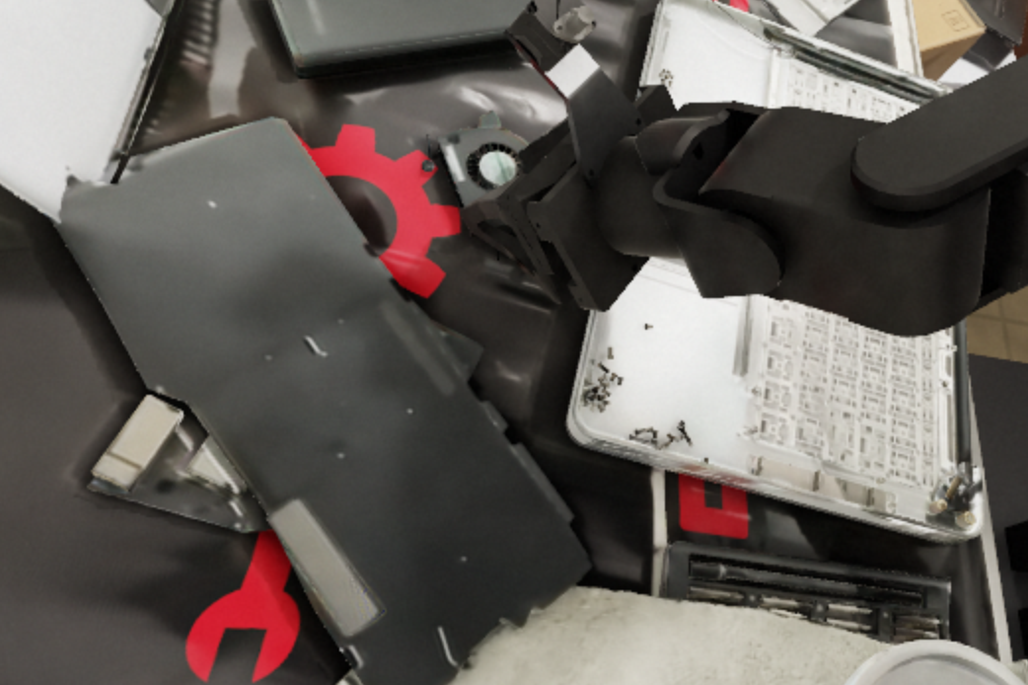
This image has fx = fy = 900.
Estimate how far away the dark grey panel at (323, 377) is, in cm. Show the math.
Real span ≈ 28.3 cm
Endpoints: (159, 150), (499, 620)
Span in the image = sqrt((499 - 159)^2 + (620 - 150)^2) = 580 px
Depth = focal length * real span / span in the image = 900 * 28.3 / 580 = 43.9 cm
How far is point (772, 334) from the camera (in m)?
0.509
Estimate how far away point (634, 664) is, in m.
0.407
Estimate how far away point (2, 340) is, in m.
0.403
